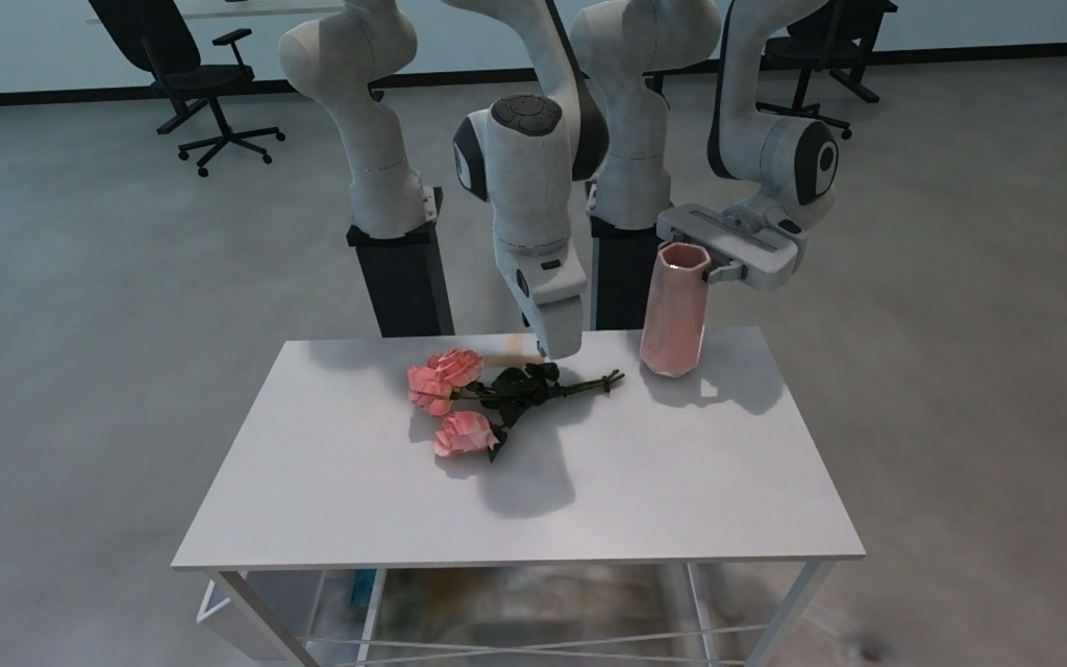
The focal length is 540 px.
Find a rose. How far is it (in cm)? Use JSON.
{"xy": [451, 376], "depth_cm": 72.1}
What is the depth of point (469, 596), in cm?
133.2
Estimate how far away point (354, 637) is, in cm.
127.4
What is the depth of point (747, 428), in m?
0.748
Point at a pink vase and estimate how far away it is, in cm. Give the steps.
Position in the image: (683, 312)
Edges: (666, 375), (687, 244)
Apparent size = sqrt((687 - 666)**2 + (375 - 244)**2) = 133 px
Actual size ~ 19.4 cm
Distance from the camera = focal length * actual size / apparent size = 540 * 19.4 / 133 = 78.8 cm
